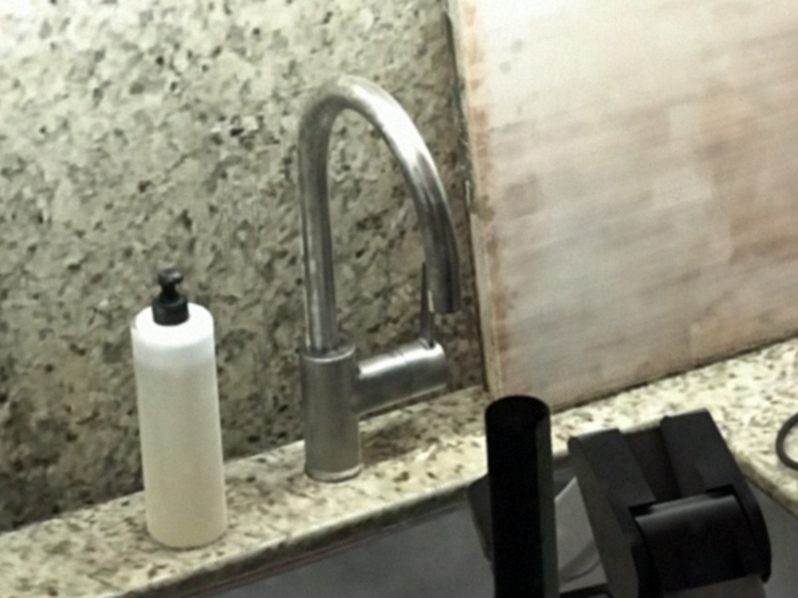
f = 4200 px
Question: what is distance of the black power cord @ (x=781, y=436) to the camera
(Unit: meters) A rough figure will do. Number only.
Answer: 3.2

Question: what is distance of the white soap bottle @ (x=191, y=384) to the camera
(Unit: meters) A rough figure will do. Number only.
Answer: 3.0

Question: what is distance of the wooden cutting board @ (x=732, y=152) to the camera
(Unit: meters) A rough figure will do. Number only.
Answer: 3.2

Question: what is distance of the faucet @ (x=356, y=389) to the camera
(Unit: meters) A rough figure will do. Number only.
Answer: 3.1

